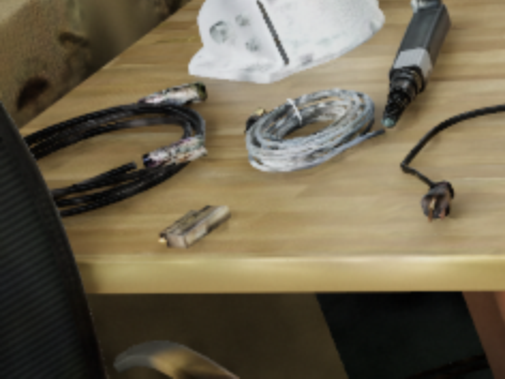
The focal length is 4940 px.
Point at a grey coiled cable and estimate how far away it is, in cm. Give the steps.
Position in the image: (343, 120)
Edges: (247, 149), (374, 110)
Span in the image = sqrt((374 - 247)**2 + (149 - 110)**2) = 133 px
True span ~ 13.1 cm
Distance from the camera = focal length * true span / span in the image = 4940 * 13.1 / 133 = 486.6 cm
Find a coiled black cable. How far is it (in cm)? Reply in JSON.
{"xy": [78, 127], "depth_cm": 513.5}
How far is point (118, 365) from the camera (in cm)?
484.5
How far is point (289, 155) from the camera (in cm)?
486.2
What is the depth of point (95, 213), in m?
4.94
